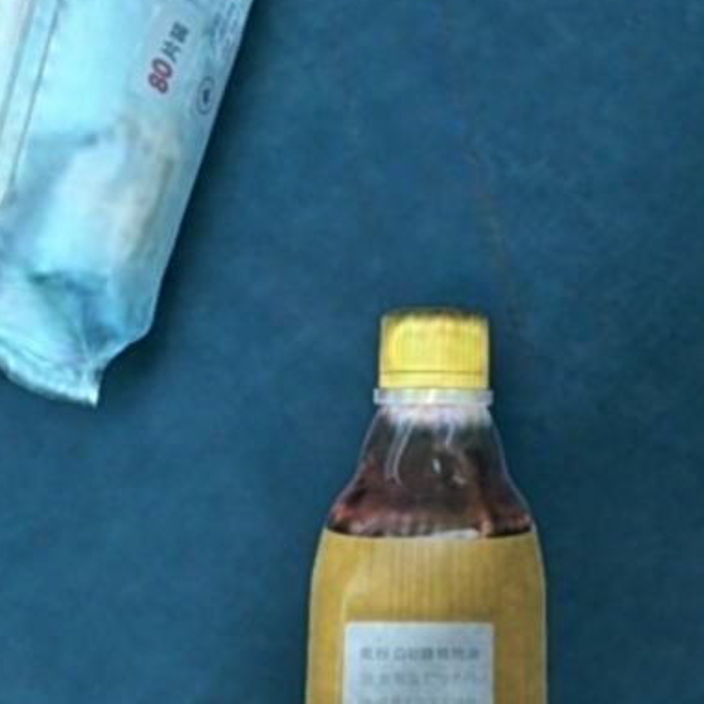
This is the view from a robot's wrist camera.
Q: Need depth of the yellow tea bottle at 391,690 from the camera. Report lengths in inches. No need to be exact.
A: 5 in
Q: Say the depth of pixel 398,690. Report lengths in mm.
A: 133 mm
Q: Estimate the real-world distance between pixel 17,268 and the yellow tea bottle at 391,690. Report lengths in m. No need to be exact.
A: 0.14 m
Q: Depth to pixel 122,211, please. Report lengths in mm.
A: 176 mm
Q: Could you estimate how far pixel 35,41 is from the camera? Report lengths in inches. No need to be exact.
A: 6 in
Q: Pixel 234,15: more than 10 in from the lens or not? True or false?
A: false
